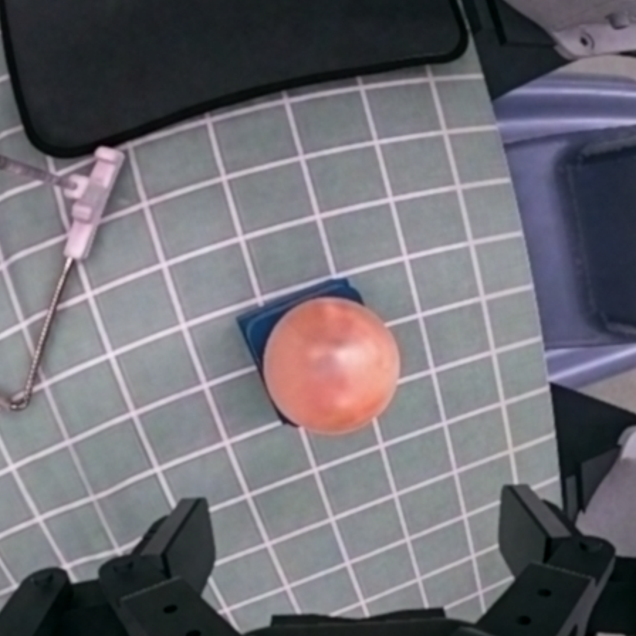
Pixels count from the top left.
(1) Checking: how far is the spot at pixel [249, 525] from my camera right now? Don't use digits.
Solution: Thirteen inches.
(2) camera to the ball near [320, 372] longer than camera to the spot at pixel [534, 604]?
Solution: Yep.
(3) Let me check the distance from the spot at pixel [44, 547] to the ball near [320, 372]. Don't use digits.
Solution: Nine inches.
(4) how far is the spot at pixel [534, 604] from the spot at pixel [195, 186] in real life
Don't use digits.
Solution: Eleven inches.
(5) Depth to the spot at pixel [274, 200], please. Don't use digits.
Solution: Twelve inches.
